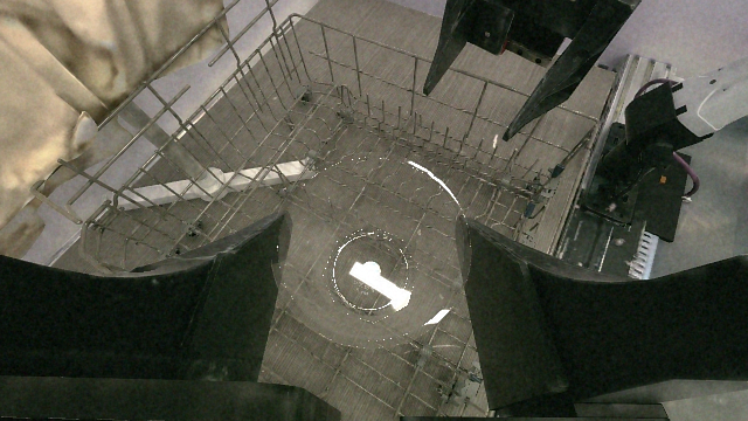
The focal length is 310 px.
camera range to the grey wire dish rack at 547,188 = 44.4 centimetres
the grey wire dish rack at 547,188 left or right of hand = Right
